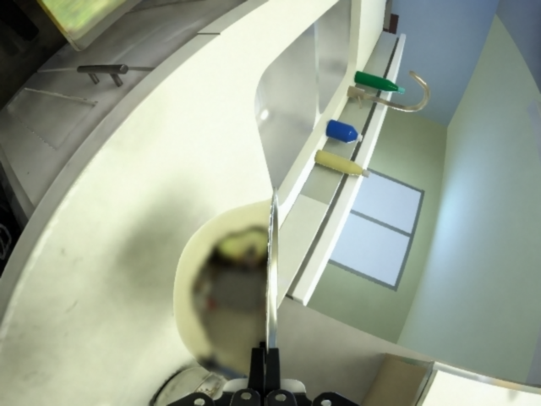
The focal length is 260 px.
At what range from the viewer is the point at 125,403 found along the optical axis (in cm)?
33.0

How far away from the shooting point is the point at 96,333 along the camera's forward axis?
0.242 metres

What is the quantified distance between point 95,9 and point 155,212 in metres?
0.284

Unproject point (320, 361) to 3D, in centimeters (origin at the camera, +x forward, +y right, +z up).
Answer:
(62.5, 14.3, -45.1)

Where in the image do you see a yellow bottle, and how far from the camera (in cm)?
(341,161), 83.7 cm

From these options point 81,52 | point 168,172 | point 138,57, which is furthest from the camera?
point 81,52

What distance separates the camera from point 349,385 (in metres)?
0.577

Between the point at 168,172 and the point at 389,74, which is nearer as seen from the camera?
the point at 168,172

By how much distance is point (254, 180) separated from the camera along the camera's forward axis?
507 mm

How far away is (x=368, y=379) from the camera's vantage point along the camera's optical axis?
0.575 meters

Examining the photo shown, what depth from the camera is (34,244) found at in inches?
5.96

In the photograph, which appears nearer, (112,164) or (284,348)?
(112,164)

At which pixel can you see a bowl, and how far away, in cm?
(245, 316), 13.8 cm

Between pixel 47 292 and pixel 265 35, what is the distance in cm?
43.4

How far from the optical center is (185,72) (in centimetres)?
24.2

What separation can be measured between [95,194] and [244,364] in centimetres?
19.3

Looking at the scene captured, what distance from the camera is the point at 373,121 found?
97.0cm

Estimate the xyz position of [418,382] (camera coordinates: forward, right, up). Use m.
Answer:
(0.346, 0.281, -0.342)

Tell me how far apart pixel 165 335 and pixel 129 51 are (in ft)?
1.665
